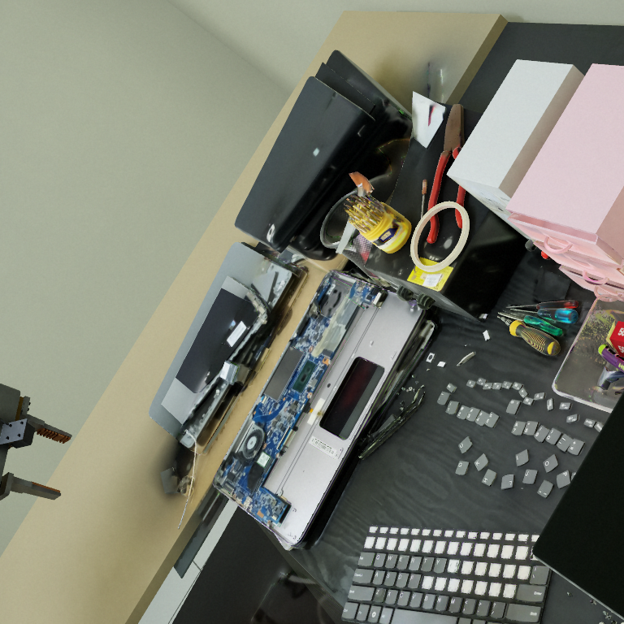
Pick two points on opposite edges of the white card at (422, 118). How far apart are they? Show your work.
Actual size ≈ 5.4 cm
Opposite edges: (414, 135), (431, 100)
Size in the image = √((431 - 414)² + (135 - 100)²) = 39 px
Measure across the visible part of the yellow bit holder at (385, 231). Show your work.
Actual size ≈ 4.9 cm
Opposite edges: (368, 241), (392, 208)
Size in the image = √((392 - 368)² + (241 - 208)²) = 41 px
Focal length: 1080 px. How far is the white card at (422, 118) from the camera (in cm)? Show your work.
Depth = focal length · actual size / size in the image = 1080 · 5.4 / 39 = 149.5 cm
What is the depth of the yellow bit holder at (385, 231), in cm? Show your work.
Depth = focal length · actual size / size in the image = 1080 · 4.9 / 41 = 129.1 cm
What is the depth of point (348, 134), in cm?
143.3
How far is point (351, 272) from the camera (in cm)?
149.9
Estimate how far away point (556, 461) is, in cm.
106.4
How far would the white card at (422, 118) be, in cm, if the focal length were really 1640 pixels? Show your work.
Depth = focal length · actual size / size in the image = 1640 · 5.4 / 39 = 227.1 cm
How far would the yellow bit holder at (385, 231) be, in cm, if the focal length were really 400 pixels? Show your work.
Depth = focal length · actual size / size in the image = 400 · 4.9 / 41 = 47.8 cm
